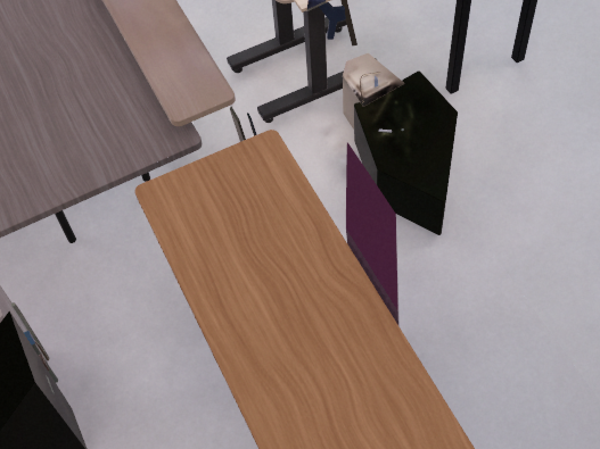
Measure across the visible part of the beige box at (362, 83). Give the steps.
Physical size ≈ 19.5 cm
Endpoints: (342, 102), (383, 65)
Size in pixels = √((383 − 342)² + (102 − 65)²) = 55 px
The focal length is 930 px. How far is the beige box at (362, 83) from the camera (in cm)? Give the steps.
Depth = focal length × physical size / size in pixels = 930 × 19.5 / 55 = 329.7 cm
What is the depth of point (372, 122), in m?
3.05
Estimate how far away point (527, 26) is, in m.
3.25
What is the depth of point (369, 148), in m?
3.00
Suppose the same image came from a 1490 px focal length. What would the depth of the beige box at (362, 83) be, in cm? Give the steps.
Depth = focal length × physical size / size in pixels = 1490 × 19.5 / 55 = 528.3 cm
